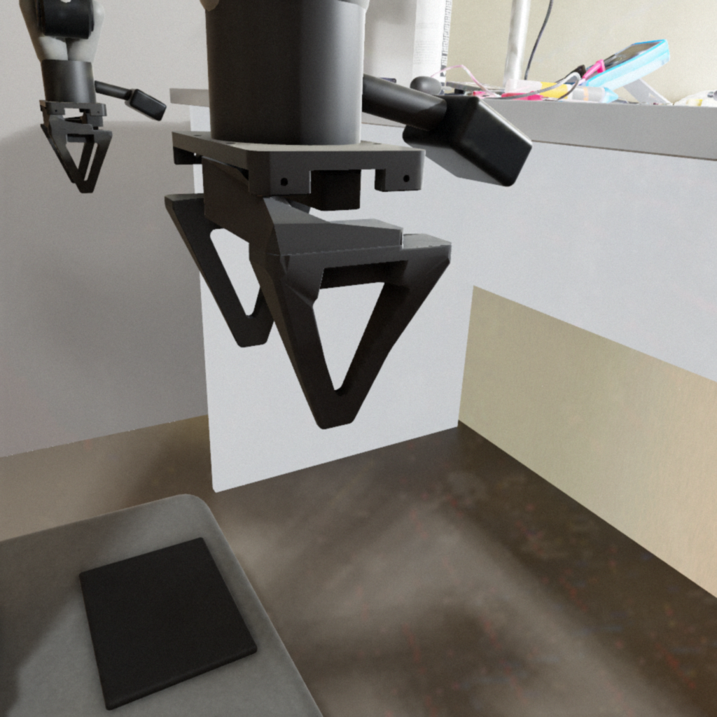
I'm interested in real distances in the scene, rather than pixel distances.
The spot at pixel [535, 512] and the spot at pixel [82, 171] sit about nine hundred eighty-five millimetres from each other.
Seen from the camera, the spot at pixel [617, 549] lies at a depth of one thousand one hundred thirty-two millimetres.
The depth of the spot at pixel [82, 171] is eight hundred thirty-one millimetres.
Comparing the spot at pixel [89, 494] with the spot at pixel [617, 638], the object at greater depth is the spot at pixel [89, 494].
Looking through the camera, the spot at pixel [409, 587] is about one thousand twenty-three millimetres away.
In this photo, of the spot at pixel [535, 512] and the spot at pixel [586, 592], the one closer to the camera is the spot at pixel [586, 592].
